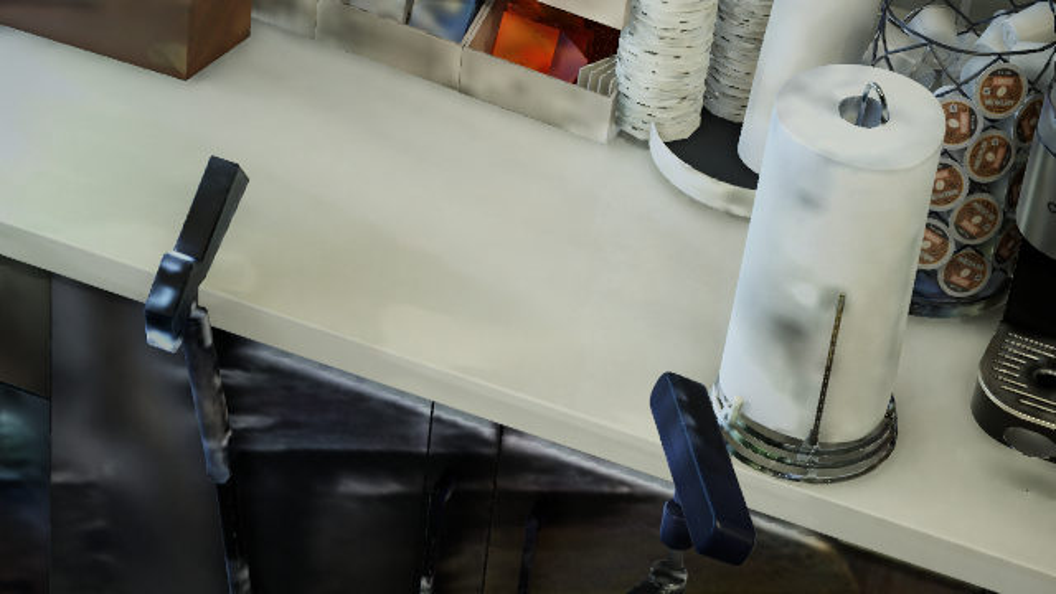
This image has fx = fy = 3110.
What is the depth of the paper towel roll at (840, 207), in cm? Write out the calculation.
Physical span ≈ 31.7 cm
Edges: (795, 437), (869, 66)
Span in pixels = √((869 - 795)² + (437 - 66)²) = 378 px
Distance = focal length · physical span / span in pixels = 3110 · 31.7 / 378 = 260.8 cm
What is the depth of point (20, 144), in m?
2.912
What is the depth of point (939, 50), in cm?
281.2
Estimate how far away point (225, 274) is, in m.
2.784
